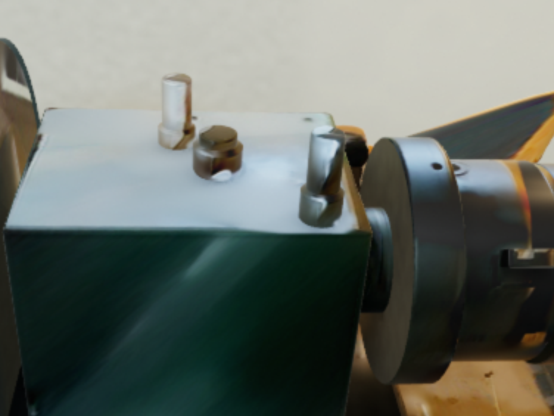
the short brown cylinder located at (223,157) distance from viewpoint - 55.6 centimeters
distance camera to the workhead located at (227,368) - 57.0 centimeters
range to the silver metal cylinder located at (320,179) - 50.8 centimeters
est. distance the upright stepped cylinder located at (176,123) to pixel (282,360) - 18.7 centimeters
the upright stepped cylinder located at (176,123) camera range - 59.4 centimeters
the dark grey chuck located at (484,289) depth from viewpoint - 57.8 centimeters
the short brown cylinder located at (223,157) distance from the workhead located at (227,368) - 14.8 centimeters
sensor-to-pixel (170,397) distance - 58.0 centimeters
